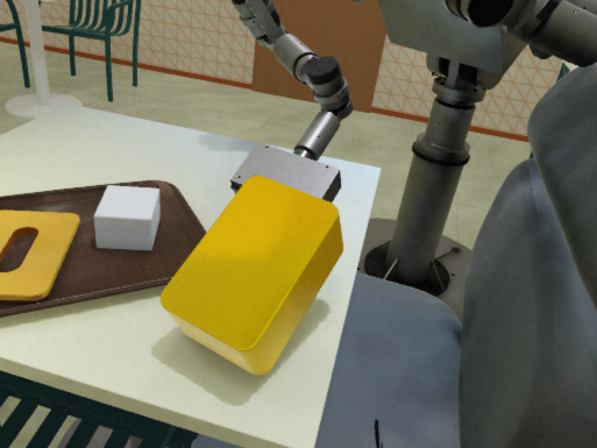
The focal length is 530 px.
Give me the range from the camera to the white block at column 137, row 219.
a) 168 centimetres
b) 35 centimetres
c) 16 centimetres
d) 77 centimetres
d)

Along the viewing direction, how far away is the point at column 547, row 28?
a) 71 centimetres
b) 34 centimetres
a)

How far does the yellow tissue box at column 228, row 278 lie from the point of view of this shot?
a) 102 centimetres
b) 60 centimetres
b)

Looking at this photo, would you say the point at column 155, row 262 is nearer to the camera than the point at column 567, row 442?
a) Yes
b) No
b)

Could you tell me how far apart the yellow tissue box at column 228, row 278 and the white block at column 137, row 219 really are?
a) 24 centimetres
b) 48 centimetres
a)

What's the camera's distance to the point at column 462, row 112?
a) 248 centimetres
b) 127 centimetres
b)

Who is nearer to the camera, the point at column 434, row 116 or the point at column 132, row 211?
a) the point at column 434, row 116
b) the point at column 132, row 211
b)

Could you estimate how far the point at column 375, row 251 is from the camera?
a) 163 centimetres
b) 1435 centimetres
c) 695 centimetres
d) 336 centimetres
a)

